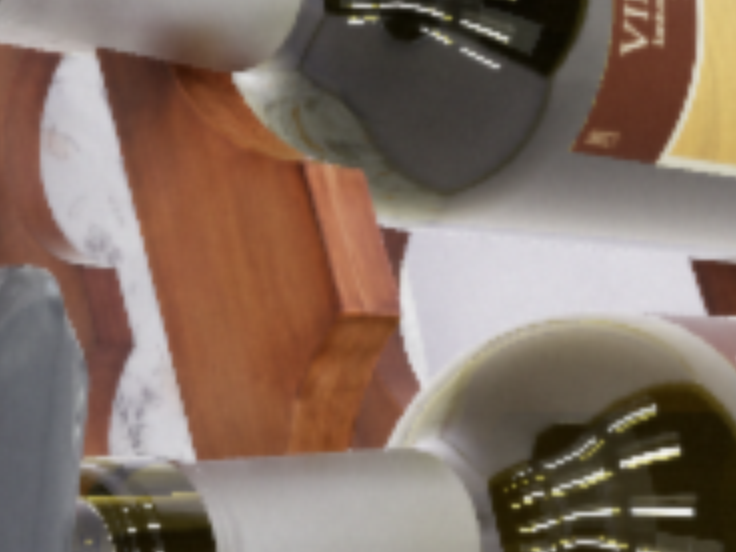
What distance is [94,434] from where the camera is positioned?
0.67 m

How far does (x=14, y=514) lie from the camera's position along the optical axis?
0.14m

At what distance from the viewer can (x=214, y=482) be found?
1.017 feet

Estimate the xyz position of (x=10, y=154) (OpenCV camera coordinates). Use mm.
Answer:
(-108, -37, 692)

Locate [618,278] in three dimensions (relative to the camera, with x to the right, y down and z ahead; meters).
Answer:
(0.094, 0.001, 0.848)

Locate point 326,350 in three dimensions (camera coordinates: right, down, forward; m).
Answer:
(-0.006, 0.011, 0.353)

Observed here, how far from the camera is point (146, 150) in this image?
14.94 inches

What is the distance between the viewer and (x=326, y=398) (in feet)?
1.18

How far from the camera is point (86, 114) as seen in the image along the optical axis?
76.9 centimetres

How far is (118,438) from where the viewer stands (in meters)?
0.72

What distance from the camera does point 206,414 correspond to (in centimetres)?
36.7

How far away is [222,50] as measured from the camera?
36.0 centimetres
